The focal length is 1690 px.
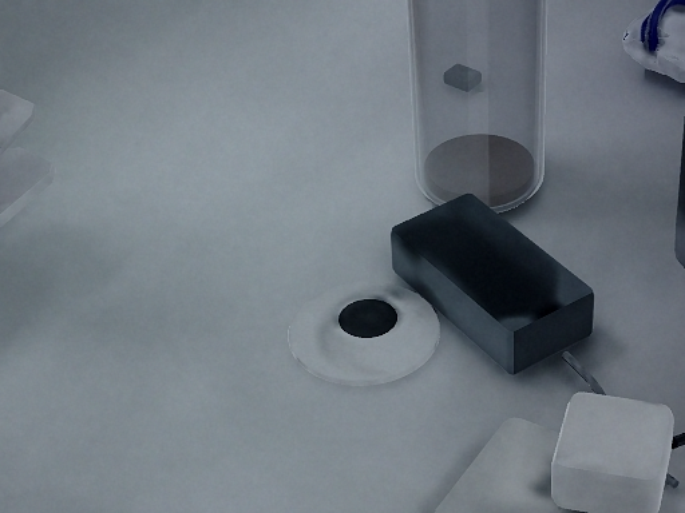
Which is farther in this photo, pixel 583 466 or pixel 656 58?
pixel 656 58

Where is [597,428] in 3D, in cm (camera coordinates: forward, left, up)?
(68.7, -10.4, -7.0)

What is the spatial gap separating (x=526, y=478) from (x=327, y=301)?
0.17 meters

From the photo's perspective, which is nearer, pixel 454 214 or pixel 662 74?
pixel 454 214

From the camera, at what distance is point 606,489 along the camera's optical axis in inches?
26.50

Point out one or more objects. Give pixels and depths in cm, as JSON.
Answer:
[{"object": "white charger", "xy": [608, 446], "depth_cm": 67.8}, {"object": "black power adapter", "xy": [475, 249], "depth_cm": 82.5}, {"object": "white round cable grommet", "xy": [387, 345], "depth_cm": 81.4}]

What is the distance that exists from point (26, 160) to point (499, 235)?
0.25 m

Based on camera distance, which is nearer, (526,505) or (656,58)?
(526,505)

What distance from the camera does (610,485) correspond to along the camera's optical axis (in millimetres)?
671

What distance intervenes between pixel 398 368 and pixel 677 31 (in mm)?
292

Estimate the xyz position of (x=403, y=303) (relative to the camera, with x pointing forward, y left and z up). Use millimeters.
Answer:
(837, -30, -24)

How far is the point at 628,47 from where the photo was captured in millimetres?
976

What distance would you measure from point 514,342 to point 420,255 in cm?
7.3

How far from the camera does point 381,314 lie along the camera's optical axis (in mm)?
832

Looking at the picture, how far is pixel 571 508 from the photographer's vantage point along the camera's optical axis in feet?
2.25

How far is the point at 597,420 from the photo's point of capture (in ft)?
2.27

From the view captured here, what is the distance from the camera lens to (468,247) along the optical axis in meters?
0.83

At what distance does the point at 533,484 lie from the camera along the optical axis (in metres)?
0.70
